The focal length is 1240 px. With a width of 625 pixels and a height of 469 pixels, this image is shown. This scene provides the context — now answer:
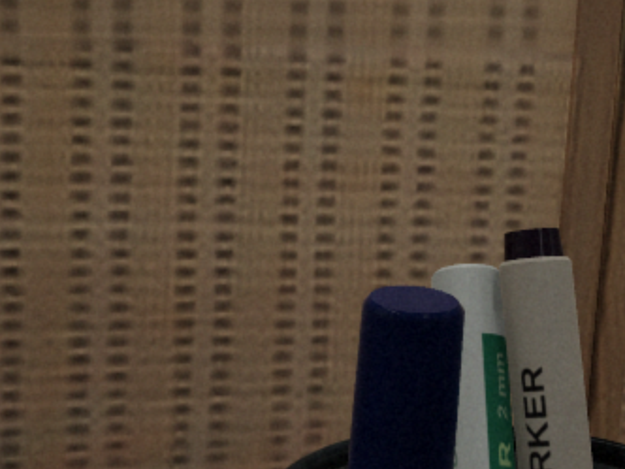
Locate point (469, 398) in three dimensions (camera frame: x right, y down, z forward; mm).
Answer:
(29, 30, 231)

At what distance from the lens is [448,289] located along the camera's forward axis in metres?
0.239

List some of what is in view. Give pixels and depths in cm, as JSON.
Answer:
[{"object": "white marker", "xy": [529, 313], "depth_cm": 23.1}]

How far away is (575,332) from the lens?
233mm

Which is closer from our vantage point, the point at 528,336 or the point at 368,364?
the point at 368,364

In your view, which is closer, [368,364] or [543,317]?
[368,364]

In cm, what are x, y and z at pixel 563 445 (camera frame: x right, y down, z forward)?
(4.6, 3.9, 22.8)

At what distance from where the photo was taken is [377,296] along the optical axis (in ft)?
0.587

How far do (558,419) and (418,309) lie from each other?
0.067m

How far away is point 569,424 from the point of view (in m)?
0.229

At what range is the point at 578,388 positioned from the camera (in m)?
0.231

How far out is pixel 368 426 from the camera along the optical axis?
0.178 m

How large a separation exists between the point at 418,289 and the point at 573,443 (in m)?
0.063

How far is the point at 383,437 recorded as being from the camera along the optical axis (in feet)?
0.580

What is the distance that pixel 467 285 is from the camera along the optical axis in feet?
0.781
